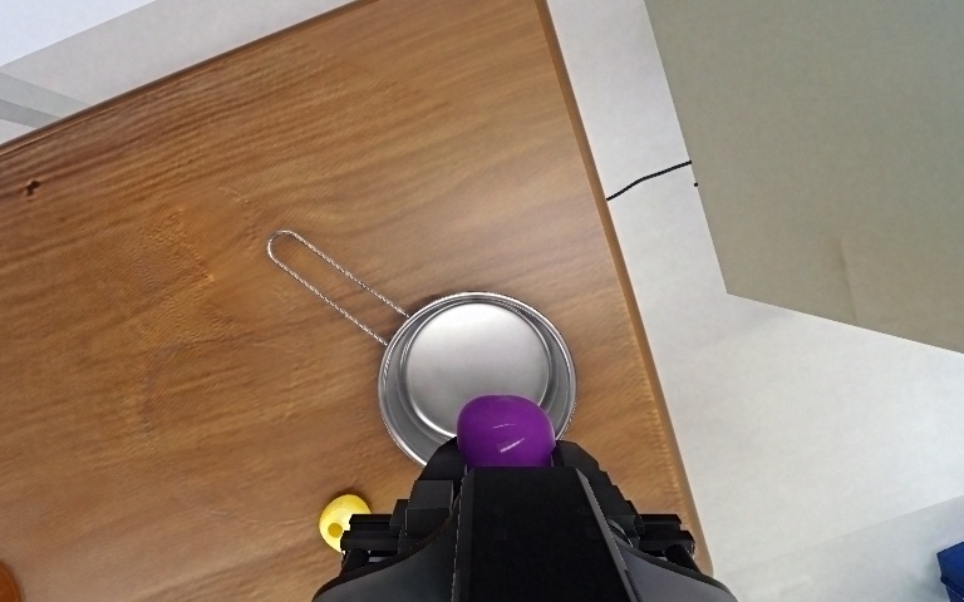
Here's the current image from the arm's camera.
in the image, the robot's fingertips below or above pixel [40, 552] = Above.
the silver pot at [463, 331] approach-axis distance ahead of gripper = 6.2 cm.
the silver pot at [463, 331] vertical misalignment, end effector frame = 3.9 cm up.
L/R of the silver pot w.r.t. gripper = Left.
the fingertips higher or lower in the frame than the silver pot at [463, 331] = Lower.
